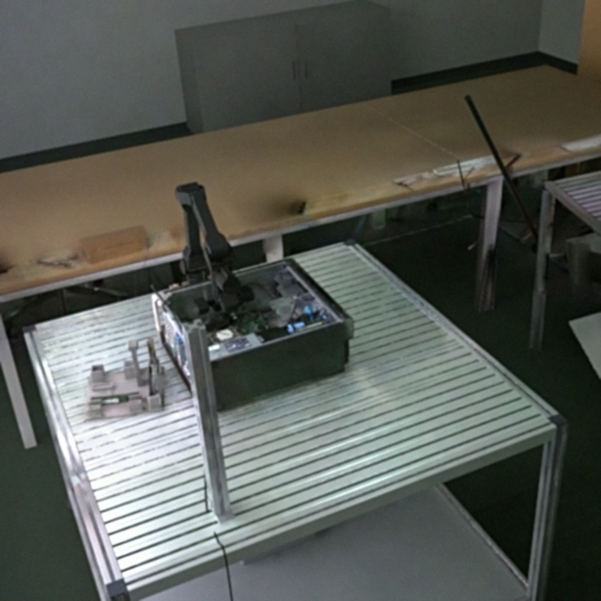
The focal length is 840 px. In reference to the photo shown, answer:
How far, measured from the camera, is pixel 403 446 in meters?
2.130

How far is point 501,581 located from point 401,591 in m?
0.311

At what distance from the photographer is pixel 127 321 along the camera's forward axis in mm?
2722

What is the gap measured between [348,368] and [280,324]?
306 mm

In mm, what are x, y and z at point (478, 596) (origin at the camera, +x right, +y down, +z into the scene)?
(538, 895, 2547)

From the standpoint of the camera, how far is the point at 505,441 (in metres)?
2.121

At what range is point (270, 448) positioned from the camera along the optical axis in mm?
2153

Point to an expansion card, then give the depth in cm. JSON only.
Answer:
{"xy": [152, 377], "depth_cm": 231.0}

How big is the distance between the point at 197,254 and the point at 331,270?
0.485 m

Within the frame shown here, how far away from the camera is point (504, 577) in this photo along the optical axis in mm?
2604

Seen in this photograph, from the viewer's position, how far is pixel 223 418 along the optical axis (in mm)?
2268

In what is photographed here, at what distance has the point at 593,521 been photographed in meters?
2.972

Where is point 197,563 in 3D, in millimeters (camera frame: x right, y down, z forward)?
(-225, 576, 1843)

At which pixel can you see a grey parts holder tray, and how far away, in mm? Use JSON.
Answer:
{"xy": [116, 386], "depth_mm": 2408}

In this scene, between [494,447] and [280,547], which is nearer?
[494,447]

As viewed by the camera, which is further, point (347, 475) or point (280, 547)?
point (280, 547)

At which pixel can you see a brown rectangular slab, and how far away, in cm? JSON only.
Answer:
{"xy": [115, 240], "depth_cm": 339.5}

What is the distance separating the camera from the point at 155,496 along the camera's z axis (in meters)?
2.029

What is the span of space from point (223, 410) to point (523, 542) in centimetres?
127.9

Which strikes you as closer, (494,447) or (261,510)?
(261,510)
